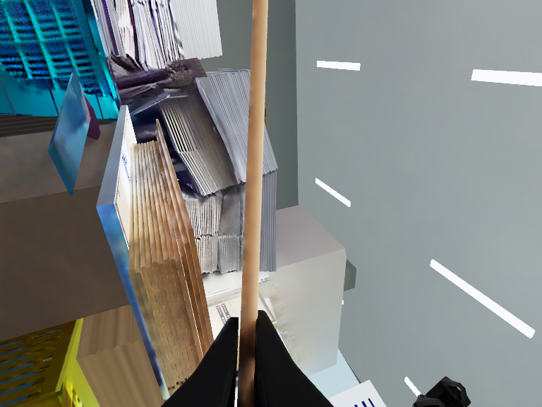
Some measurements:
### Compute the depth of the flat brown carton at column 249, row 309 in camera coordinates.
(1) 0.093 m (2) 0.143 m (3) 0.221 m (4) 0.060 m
1

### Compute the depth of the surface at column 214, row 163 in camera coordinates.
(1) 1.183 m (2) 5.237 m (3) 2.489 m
1

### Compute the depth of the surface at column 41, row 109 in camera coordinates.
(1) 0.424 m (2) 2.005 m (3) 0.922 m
3

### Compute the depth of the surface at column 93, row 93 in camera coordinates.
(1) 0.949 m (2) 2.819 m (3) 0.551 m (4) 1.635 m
1

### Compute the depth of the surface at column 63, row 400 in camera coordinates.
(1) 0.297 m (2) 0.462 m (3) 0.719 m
2

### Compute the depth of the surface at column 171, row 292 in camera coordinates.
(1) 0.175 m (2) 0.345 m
2

